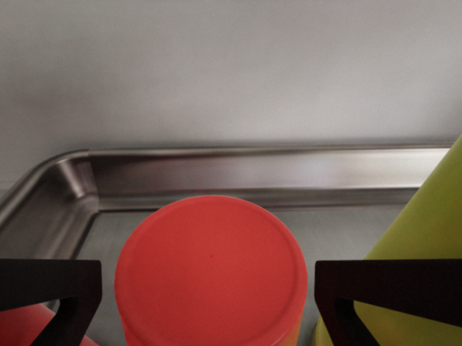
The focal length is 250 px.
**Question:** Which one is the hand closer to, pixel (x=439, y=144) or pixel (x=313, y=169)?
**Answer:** pixel (x=313, y=169)

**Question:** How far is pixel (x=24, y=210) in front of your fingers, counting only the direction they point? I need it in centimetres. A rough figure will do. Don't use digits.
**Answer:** ten centimetres

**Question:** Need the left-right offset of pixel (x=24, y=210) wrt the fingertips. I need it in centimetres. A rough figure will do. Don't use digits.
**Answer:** fourteen centimetres left

